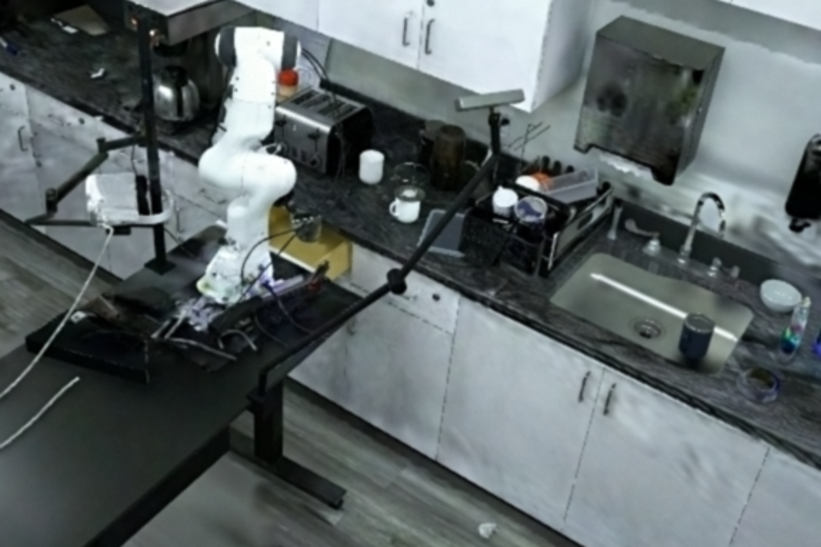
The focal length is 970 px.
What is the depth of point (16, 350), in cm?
249.5
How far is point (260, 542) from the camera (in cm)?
306.9
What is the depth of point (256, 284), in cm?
268.4
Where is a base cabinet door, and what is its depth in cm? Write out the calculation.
Position in the image: (667, 492)
Edges: (582, 453), (740, 518)
Apparent size = √((740 − 582)² + (518 − 453)²) = 171 px
Real size ≈ 47.2 cm
Depth = focal length × real size ÷ apparent size = 970 × 47.2 ÷ 171 = 267.7 cm
